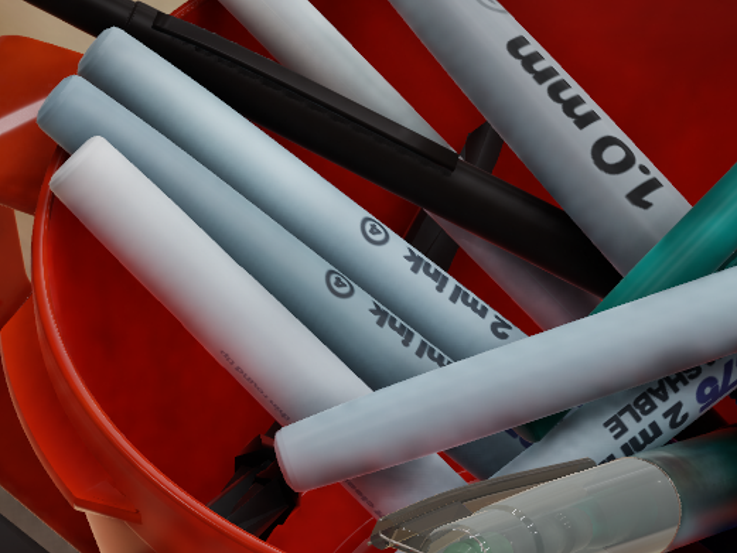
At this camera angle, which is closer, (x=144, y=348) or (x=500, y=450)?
(x=500, y=450)

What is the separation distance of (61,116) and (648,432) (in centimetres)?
8.0

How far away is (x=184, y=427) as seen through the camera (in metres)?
0.444

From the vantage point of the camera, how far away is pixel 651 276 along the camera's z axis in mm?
399

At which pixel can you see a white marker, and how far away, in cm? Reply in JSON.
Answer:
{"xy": [231, 314], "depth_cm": 39.4}

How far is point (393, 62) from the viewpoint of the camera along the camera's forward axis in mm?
452

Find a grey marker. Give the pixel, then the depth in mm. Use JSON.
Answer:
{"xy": [563, 147], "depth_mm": 414}

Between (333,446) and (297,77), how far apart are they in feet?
0.174

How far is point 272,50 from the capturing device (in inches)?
16.68

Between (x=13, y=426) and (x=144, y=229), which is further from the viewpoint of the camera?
(x=13, y=426)

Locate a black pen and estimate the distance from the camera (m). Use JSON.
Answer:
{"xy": [565, 242], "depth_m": 0.420}

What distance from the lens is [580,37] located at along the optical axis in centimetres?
45.5

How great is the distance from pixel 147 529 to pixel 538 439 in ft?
0.175

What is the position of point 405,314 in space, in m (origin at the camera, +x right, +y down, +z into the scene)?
(0.005, 0.005, 0.414)

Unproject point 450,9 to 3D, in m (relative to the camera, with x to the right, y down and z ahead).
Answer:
(0.010, -0.034, 0.422)

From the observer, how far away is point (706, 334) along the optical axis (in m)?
0.384

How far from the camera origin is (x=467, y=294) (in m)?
0.416

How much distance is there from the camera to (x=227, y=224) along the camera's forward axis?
401 mm

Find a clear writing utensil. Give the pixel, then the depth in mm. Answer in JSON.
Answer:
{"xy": [662, 507], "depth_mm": 376}

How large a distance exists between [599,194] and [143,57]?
5.9 cm

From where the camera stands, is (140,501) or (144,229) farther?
(144,229)
